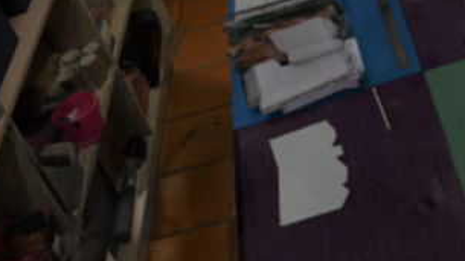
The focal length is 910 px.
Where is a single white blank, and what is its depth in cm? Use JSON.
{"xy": [314, 170], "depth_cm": 185.9}
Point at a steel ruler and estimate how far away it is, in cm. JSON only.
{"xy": [398, 49], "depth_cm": 210.4}
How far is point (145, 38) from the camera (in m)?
3.64
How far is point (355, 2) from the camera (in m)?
2.33
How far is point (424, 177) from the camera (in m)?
1.75
